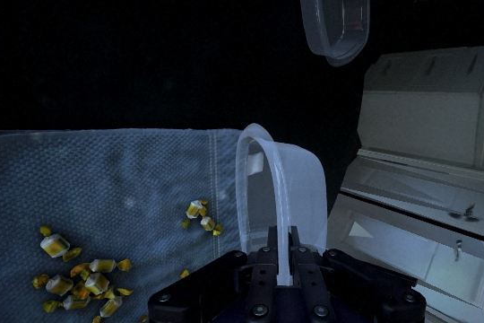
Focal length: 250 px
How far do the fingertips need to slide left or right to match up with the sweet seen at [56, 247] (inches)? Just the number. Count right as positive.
-9.0
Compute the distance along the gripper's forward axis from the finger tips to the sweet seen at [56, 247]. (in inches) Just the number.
1.7
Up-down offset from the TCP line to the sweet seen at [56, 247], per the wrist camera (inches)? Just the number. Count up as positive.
-1.3
